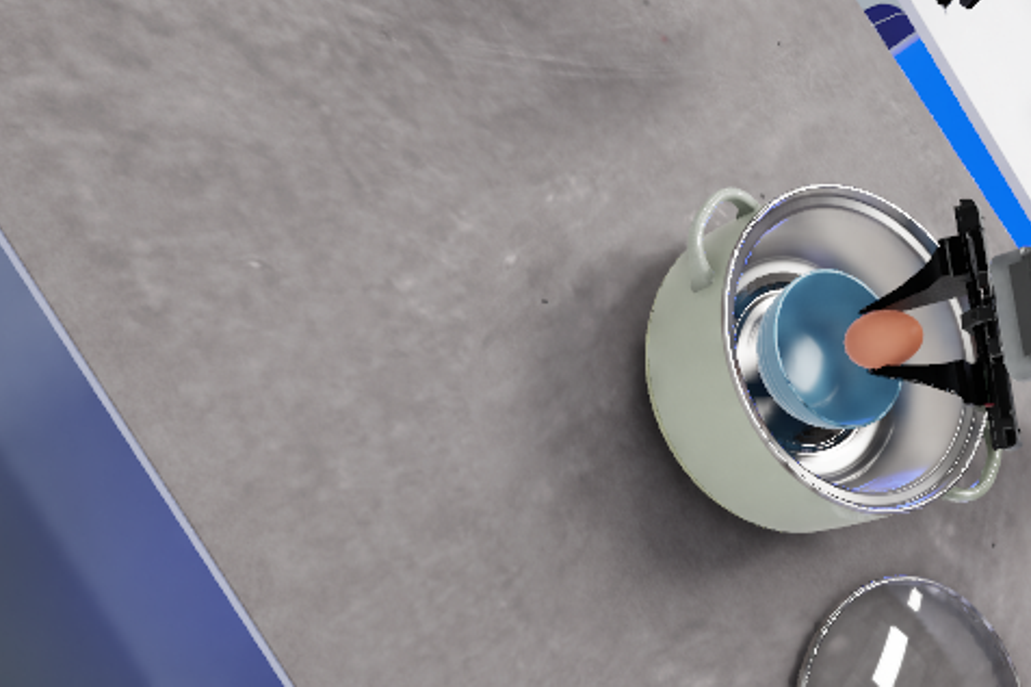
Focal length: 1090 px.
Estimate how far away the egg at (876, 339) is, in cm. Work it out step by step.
Physical size ≈ 5.4 cm
Opposite edges: (844, 339), (922, 339)
Apparent size = 922 − 844 = 78 px
Depth = focal length × physical size ÷ apparent size = 1090 × 5.4 ÷ 78 = 75.5 cm
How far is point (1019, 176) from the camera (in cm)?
112.6
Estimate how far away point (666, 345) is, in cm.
77.3
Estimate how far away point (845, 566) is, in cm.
85.9
